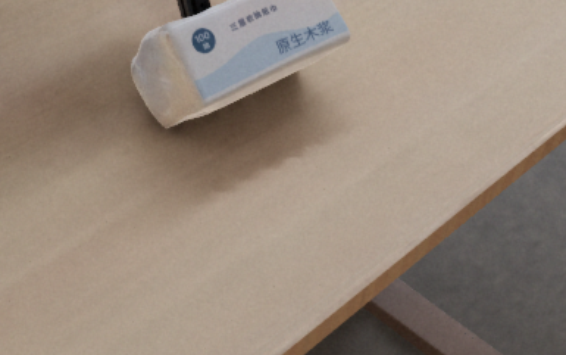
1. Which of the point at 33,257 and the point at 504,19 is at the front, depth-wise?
The point at 33,257
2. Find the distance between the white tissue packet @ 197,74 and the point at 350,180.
15.5 centimeters
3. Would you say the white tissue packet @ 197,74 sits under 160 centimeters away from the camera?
Yes
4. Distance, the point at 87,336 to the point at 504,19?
54.1 centimeters
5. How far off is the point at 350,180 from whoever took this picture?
91.4 centimeters
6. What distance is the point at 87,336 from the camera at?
78.2 centimeters
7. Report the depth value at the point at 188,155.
91.6 centimeters
